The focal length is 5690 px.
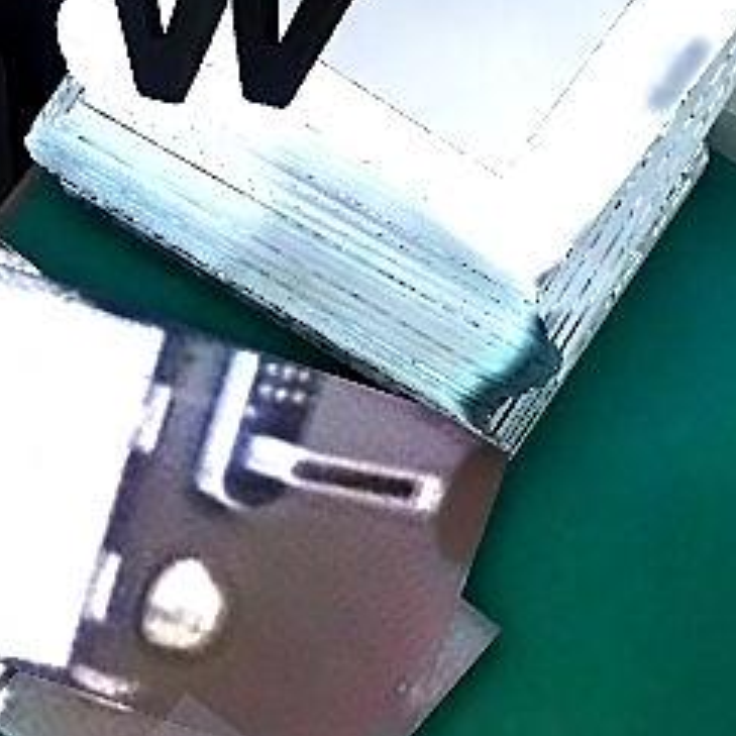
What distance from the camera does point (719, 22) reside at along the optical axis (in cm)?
154.8

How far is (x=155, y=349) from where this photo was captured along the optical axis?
1635mm

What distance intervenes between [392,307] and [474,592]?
0.100 meters

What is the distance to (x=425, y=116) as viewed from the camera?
153.3cm

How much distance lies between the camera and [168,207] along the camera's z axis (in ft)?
5.221

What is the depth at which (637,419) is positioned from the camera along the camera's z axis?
64.75 inches

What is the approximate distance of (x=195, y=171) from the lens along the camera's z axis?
1.574 m

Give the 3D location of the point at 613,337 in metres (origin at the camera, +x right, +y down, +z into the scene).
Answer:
(0.071, -0.009, 1.653)

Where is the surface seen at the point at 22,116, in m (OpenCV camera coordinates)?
(-0.151, -0.110, 2.492)

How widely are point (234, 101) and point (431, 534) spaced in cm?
14.9

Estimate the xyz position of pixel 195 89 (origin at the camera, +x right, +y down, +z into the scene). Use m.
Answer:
(-0.047, -0.076, 1.552)

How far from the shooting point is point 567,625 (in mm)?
1622

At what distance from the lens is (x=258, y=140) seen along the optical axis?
1.552m

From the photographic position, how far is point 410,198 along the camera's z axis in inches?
60.57

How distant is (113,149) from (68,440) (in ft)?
0.300

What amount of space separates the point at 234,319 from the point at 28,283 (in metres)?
0.061
